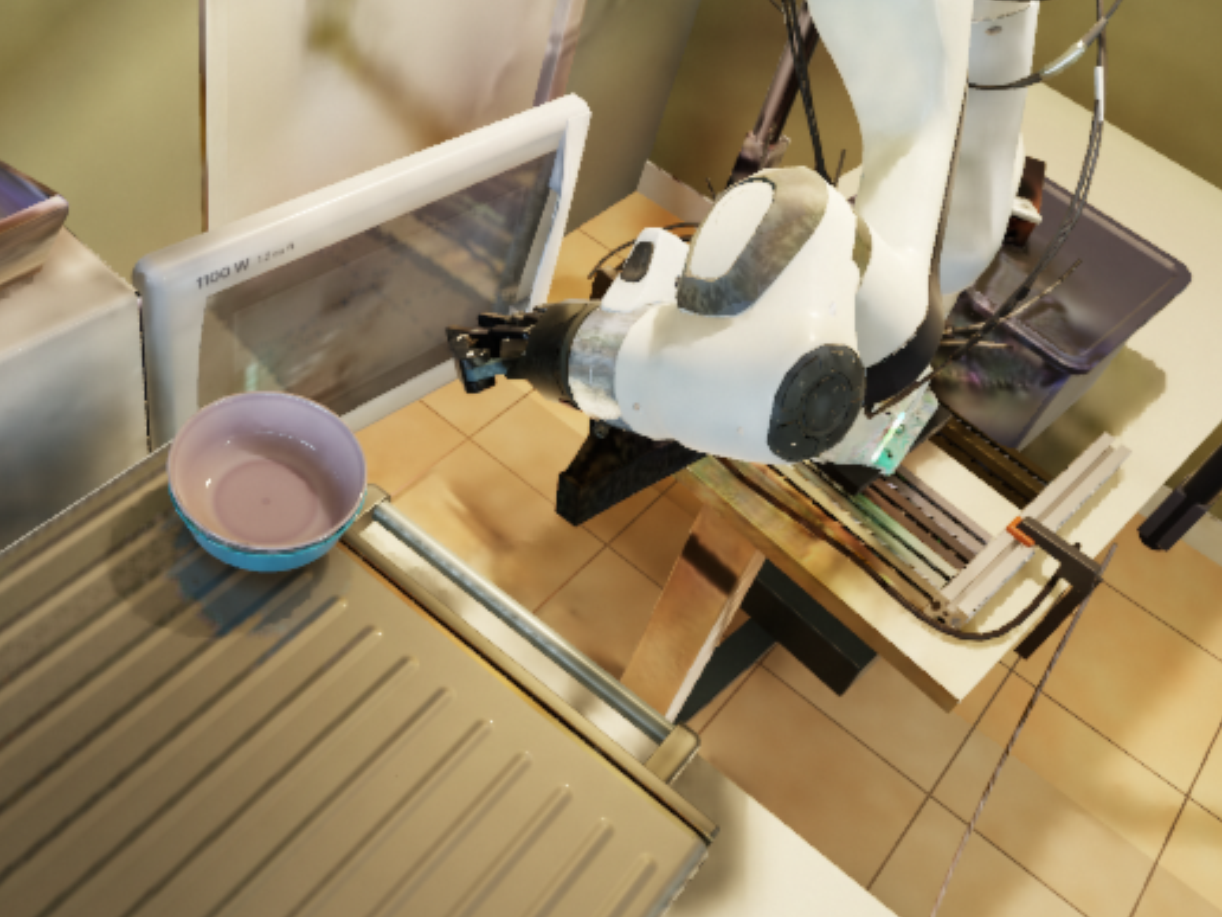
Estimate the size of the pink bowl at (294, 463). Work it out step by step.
True size ≈ 11.5 cm
Edge pixels: (168, 472), (366, 472)
Size in pixels = 366 - 168 = 198 px
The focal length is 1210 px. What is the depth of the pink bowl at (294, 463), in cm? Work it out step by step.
Distance = focal length * true size / size in pixels = 1210 * 11.5 / 198 = 70.3 cm
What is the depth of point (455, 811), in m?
0.65
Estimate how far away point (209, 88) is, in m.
1.65
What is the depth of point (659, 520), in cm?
237.7
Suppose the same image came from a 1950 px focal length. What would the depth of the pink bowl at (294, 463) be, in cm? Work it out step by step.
Distance = focal length * true size / size in pixels = 1950 * 11.5 / 198 = 113.3 cm
